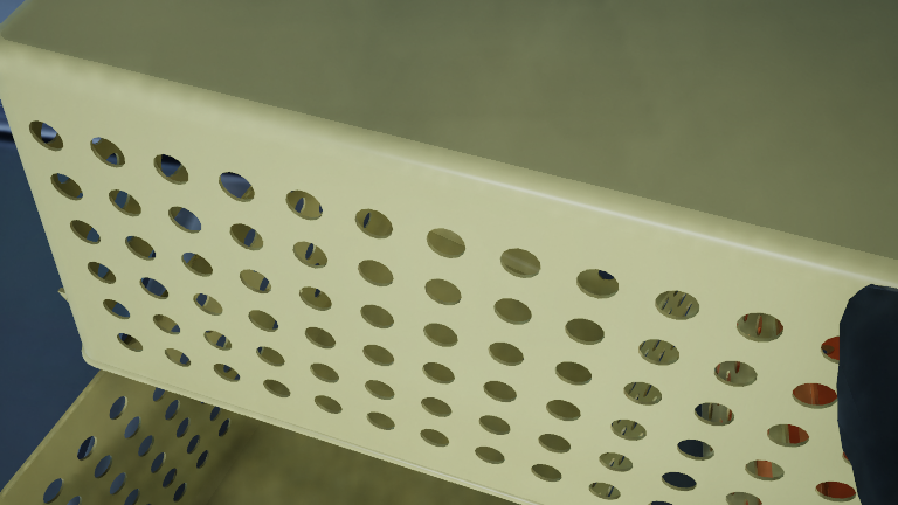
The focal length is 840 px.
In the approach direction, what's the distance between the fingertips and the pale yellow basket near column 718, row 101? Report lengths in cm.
8.8 cm
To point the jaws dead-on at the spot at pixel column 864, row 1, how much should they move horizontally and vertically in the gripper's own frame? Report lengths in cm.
right by 9.8 cm; up by 2.2 cm
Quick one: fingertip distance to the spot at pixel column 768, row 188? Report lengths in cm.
9.4 cm
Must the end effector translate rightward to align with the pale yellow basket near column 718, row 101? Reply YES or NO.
YES
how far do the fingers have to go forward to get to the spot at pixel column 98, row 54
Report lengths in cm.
9.7 cm
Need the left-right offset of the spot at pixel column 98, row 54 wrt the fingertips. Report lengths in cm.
left by 6.2 cm
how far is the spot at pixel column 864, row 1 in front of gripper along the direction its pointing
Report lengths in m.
0.115 m
